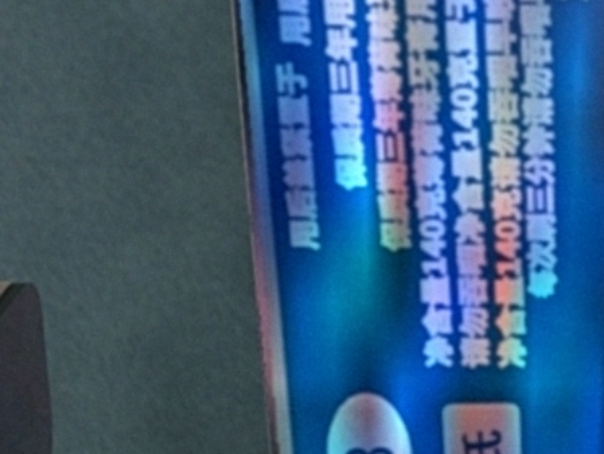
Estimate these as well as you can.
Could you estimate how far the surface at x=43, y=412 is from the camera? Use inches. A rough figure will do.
6 inches
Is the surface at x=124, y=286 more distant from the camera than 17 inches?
no
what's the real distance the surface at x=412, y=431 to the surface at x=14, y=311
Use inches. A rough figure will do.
2 inches
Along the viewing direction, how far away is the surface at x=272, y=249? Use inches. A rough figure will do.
7 inches
